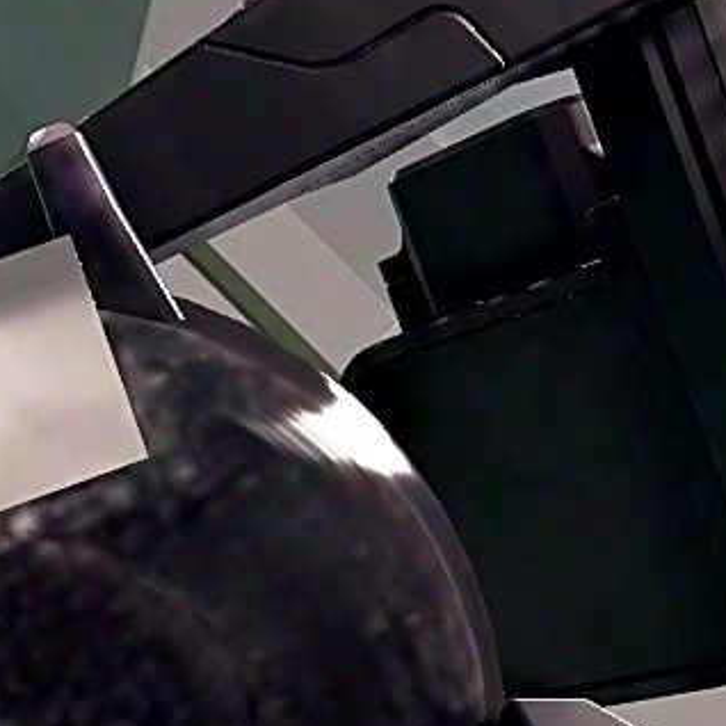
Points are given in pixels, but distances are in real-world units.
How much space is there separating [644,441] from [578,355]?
12mm

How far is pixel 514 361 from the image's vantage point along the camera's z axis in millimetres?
213

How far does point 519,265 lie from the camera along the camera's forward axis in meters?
0.218

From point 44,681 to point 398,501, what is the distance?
1.8cm

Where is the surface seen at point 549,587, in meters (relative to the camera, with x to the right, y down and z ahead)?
(0.021, 0.026, 0.217)

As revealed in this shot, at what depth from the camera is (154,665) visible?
0.274 feet

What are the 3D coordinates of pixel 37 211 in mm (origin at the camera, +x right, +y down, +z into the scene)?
(-21, -10, 121)

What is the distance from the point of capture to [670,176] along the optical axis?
159 mm

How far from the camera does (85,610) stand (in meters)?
0.083

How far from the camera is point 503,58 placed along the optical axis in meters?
0.127

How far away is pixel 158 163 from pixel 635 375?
93 mm

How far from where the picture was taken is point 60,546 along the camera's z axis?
0.273 ft

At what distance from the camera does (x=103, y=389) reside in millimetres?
84

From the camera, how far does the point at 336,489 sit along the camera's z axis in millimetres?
86

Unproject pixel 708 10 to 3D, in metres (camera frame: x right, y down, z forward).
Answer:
(0.029, -0.029, 0.161)
